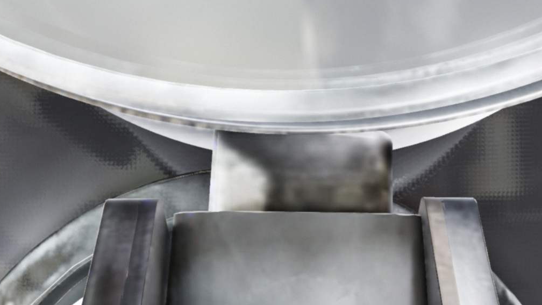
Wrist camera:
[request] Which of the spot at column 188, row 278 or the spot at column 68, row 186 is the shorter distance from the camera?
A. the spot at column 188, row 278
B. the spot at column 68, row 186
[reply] A
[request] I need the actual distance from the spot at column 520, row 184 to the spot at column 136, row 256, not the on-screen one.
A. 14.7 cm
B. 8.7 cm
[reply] A
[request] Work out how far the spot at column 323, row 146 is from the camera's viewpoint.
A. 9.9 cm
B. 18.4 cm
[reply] A
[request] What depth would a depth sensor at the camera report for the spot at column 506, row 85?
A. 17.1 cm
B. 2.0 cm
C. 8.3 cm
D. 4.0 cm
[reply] C
